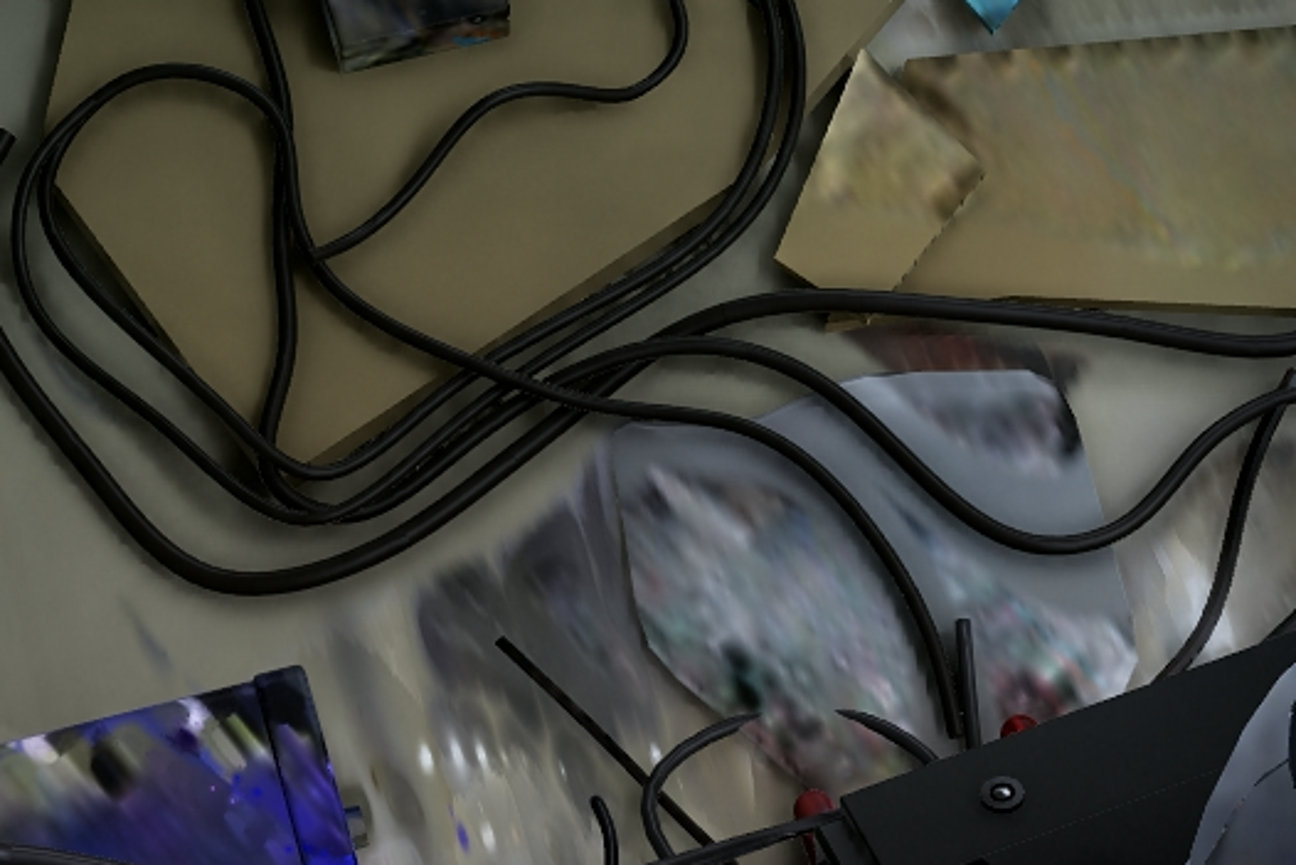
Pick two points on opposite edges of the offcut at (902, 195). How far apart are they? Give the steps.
Actual span ≈ 5.0 cm
Edges: (815, 160), (951, 216)
Span in pixels = √((951 − 815)² + (216 − 160)²) = 147 px
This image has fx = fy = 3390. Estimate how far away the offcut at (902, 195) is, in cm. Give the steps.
Depth = focal length × actual span ÷ span in pixels = 3390 × 5.0 ÷ 147 = 115.3 cm
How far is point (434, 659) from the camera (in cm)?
106.9
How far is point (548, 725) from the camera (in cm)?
105.8
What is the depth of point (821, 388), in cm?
110.2
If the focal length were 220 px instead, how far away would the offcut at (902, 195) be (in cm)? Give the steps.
Depth = focal length × actual span ÷ span in pixels = 220 × 5.0 ÷ 147 = 7.5 cm
